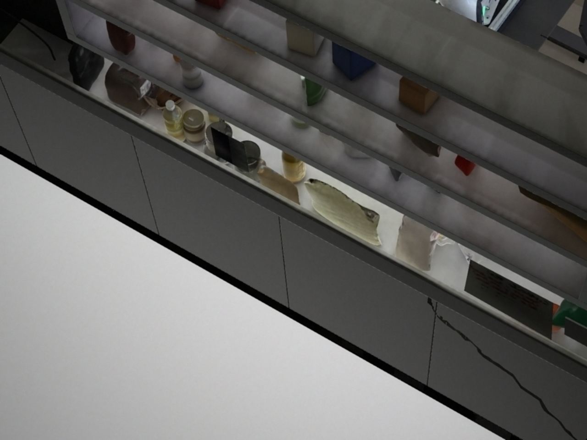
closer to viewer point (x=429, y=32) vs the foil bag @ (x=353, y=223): Point (x=429, y=32).
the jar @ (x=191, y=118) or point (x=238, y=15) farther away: The jar @ (x=191, y=118).
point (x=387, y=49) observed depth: 12 ft.
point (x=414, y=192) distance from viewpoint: 14 ft.
